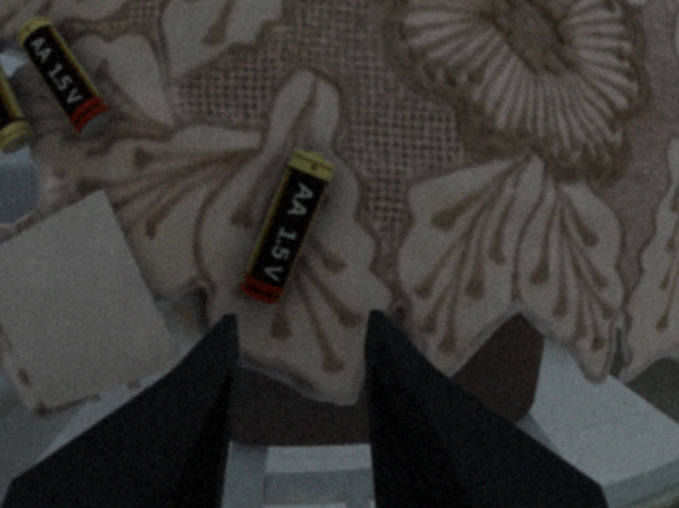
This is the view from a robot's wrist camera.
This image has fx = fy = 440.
How far is the white battery cover at (104, 302) from where the picture was taken in inches? No need to be exact. Don't use digits.
Answer:
Six inches.
Is point (524, 87) out past 2 inches from the camera?
Answer:
Yes.
Point (49, 401) to the white battery cover at (104, 302), how far in inches? No need to be exact. Don't use digits.
Answer:
Two inches.
Roughly how much farther back than point (49, 401) is point (649, 329) in inches? No need to be exact. Don't use digits.
Answer:
One inch.
What distance separates point (97, 87) from the camera in inches? No need to be exact. Don't use digits.
Answer:
Five inches.
